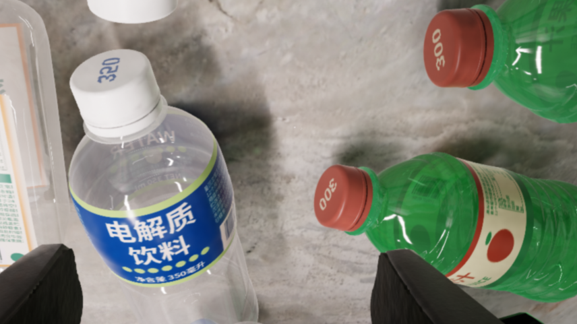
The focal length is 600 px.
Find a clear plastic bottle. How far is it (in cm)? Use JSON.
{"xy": [166, 239], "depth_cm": 22.9}
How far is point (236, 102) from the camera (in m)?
0.271
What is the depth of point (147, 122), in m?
0.216
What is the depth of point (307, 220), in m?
0.329
